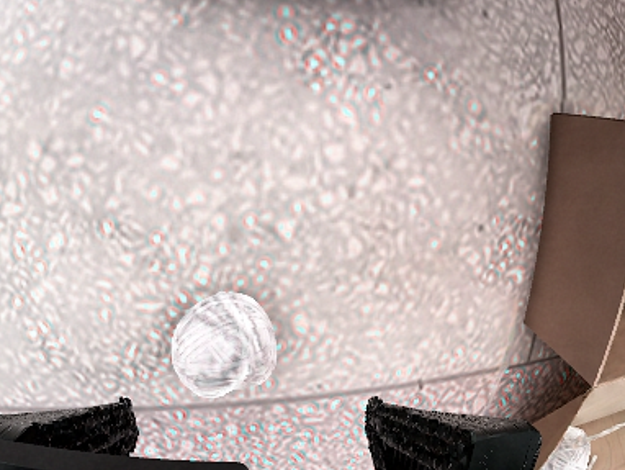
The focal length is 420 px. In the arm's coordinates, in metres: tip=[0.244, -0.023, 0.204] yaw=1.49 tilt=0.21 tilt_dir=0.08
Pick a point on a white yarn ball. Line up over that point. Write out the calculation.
White yarn ball: pixel (236, 357)
Spot straight below the gripper: (247, 269)
Offset right in the picture ≈ -0.007 m
Offset up in the picture ≈ -0.033 m
Picture right, in the arm's axes = (cos(yaw), sin(yaw)) = (cos(1.49), sin(1.49)) = (0.081, 0.997)
Picture up, in the arm's axes = (-sin(yaw), cos(yaw)) = (-0.997, 0.081)
Move = offset right × picture right + offset up × picture up = -0.007 × (0.081, 0.997) + (-0.033) × (-0.997, 0.081) = (0.032, -0.010) m
Goal = tip + move = (0.244, -0.023) + (0.032, -0.010) = (0.276, -0.033) m
Distance to move = √(0.032² + (-0.010)²) = 0.034 m
Already lined up (within 0.02 m)? 0.034 ≥ 0.02, so no
